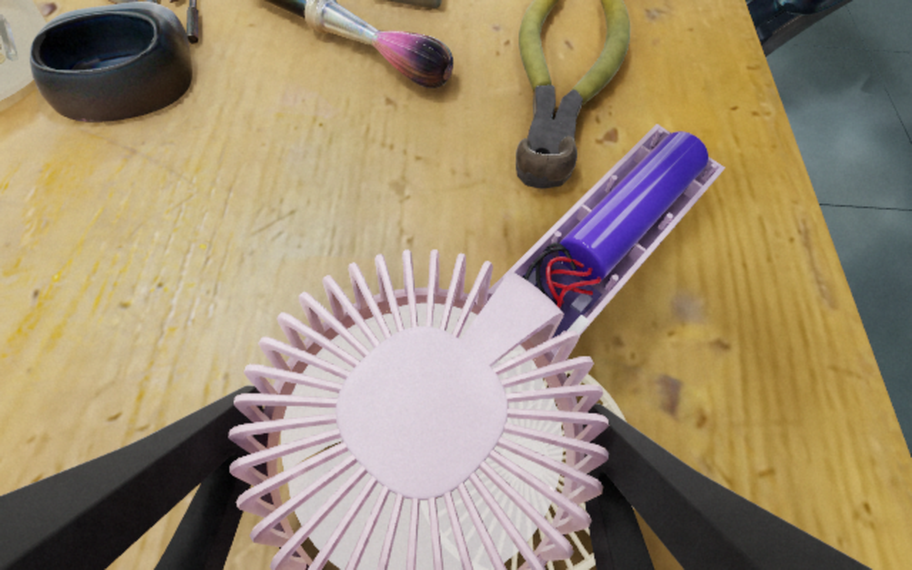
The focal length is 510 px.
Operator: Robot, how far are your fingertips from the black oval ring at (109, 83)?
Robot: 16.3 centimetres.
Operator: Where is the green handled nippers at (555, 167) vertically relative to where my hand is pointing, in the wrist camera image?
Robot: Up: 3.6 centimetres.
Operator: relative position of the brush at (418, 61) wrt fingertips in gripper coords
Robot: Left: 0.6 centimetres, then up: 6.7 centimetres, then forward: 11.7 centimetres.
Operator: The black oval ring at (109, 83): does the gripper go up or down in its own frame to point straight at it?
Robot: Up.
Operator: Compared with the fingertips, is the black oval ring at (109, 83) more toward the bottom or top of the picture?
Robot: Top.
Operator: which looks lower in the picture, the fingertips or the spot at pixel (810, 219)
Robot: The fingertips.
